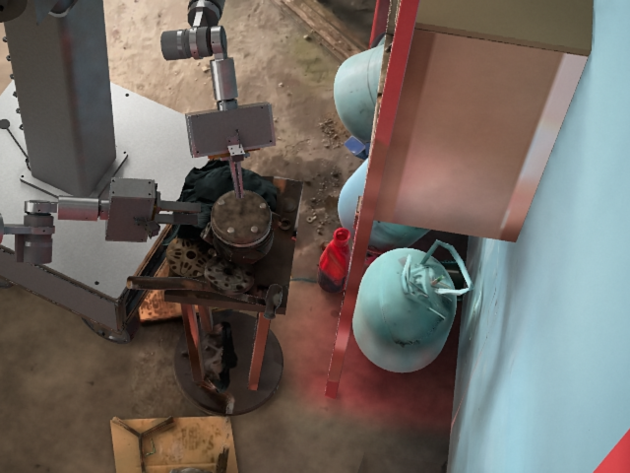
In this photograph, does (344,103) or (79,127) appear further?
(344,103)

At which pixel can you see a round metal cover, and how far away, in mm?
[239,214], 2673 mm

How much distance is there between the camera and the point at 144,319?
3366mm

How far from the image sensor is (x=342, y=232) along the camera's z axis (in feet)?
10.849

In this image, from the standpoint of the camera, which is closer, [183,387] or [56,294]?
[56,294]

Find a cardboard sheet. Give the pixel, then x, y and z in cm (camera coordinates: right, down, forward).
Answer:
(176, 442), at (-33.1, 49.3, 320.1)

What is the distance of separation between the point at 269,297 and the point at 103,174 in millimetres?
609

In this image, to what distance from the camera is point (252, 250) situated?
2.686m

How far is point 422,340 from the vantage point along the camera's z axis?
3.097m

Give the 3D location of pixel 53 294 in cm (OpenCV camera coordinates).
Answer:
(-59.7, 13.1, 306.0)

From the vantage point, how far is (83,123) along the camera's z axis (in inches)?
111.50

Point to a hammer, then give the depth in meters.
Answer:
(163, 283), 2.704 meters

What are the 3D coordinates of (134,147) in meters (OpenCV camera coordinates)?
(-0.425, -0.209, 3.149)

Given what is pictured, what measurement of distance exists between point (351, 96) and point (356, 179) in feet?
0.951

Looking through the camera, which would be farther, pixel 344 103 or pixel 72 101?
pixel 344 103

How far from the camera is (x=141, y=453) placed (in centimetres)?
316.5

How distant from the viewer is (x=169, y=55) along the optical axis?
8.445 ft

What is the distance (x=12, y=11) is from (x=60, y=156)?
0.685 m

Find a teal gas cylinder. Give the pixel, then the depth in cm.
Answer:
[393,312], 307.9 cm

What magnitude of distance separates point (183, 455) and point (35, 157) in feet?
2.587

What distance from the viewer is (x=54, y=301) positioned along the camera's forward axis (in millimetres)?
3088
